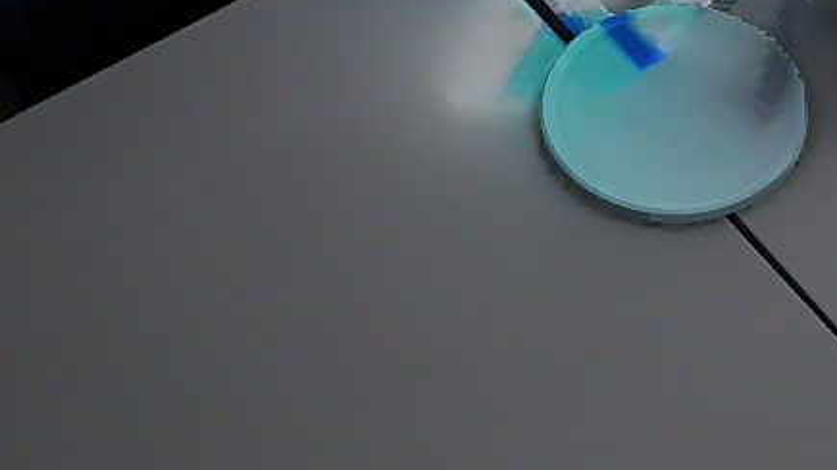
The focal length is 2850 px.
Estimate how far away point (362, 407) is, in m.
1.50
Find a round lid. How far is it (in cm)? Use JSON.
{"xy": [718, 103], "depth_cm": 161.0}
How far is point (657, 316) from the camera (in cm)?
153.3
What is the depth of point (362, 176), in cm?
159.2
